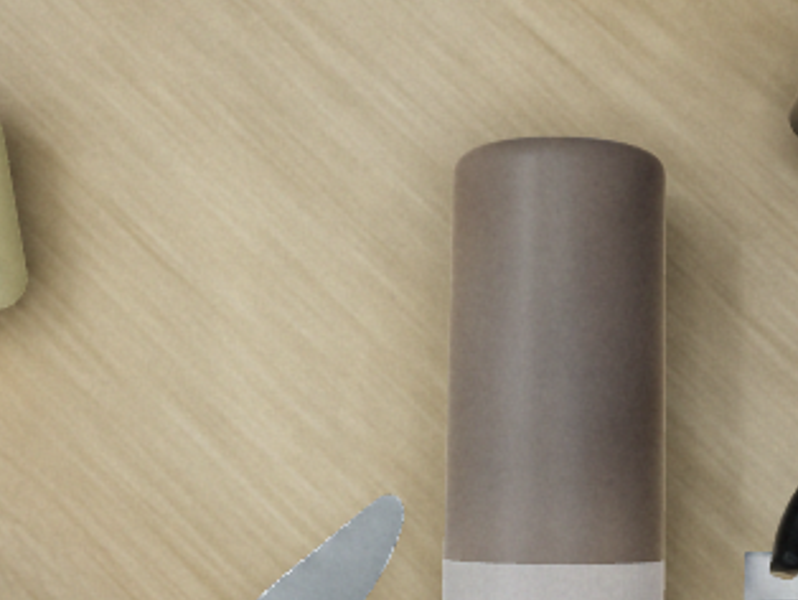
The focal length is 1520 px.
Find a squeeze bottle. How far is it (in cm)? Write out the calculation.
Location: (522, 530)
Edges: (447, 405), (665, 409)
Size in the image = √((665 - 447)² + (409 - 405)²) = 218 px
Physical size ≈ 4.7 cm
Depth = focal length × physical size / size in the image = 1520 × 4.7 / 218 = 32.8 cm
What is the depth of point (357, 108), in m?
0.370
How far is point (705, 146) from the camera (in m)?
0.369
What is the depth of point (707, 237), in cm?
36.6
